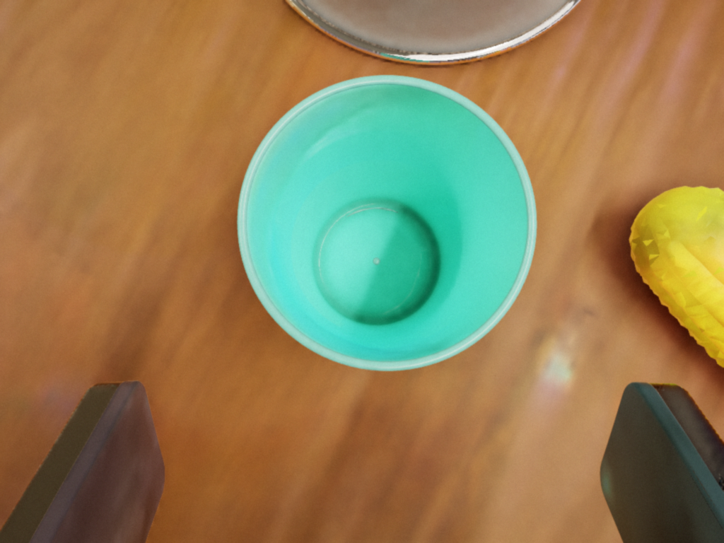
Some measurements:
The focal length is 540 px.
The scene depth at the turquoise cup near (407,259) is 0.155 m.
The direct distance between the point at (433,179) and the turquoise cup near (407,259) works out to 0.034 m.
Between the point at (155,228) and the point at (187,211), the distance is 0.010 m.
The distance of the point at (695,295) from the point at (453,34) is about 0.093 m.
Measured from the camera, the point at (187,211) is 0.159 m away.
The scene depth at the point at (695,295) is 0.133 m.
As far as I can tell, the point at (155,228) is 0.159 m from the camera.
The distance separating the point at (338,80) and the point at (510,174) is roughly 0.085 m.
